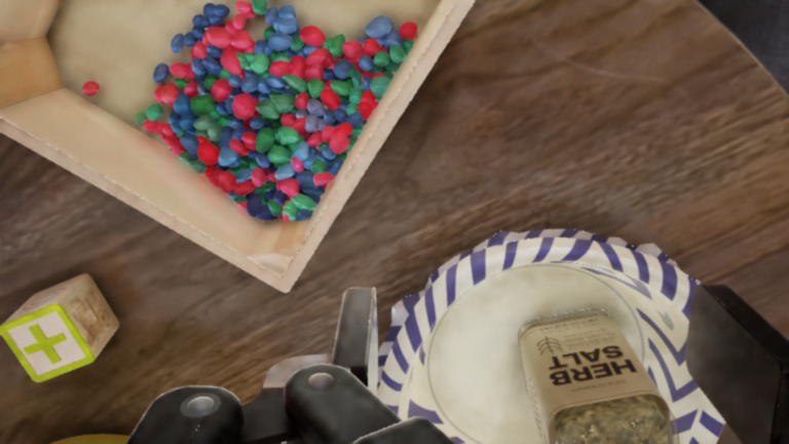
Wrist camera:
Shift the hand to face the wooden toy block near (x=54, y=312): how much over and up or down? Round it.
7in left; 2in down
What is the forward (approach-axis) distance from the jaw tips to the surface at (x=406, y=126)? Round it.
5in
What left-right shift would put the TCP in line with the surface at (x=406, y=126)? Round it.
1in left
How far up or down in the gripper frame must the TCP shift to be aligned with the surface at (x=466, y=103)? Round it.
1in up
